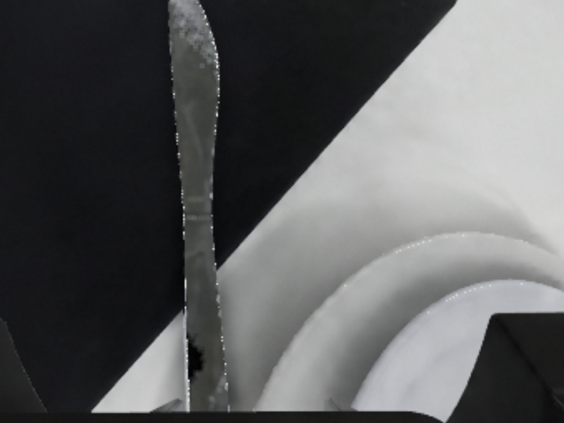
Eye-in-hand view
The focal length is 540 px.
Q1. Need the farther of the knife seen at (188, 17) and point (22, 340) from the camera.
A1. the knife seen at (188, 17)

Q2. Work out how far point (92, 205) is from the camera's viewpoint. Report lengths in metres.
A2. 0.197 metres

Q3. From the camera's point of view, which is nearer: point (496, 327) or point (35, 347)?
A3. point (496, 327)

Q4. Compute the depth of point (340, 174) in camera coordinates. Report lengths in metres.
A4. 0.250 metres

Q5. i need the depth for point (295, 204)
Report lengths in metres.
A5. 0.238 metres

